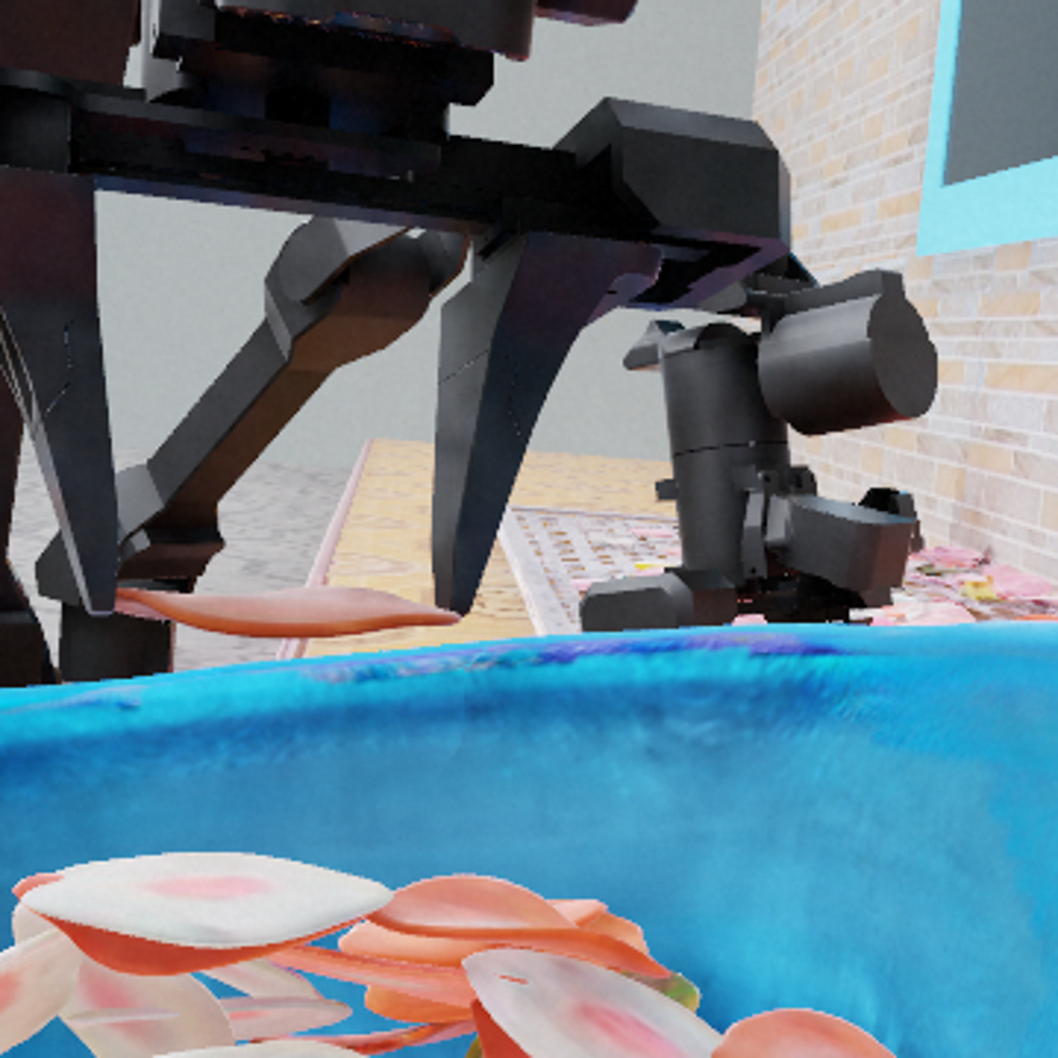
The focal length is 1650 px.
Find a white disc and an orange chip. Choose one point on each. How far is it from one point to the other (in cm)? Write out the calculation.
White disc: at (218, 897), depth ≈ 31.4 cm
Orange chip: at (304, 606), depth ≈ 29.3 cm
Offset across the image ≈ 6.0 cm
Depth offset = 31.4 − 29.3 = 2.1 cm
Distance = √(offset across the image² + depth offset²) = √(6.0² + 2.1²) = 6.4 cm
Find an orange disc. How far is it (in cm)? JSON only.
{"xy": [474, 903], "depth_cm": 36.7}
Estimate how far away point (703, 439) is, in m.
0.761
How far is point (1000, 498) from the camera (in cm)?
206.4
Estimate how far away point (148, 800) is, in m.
0.462
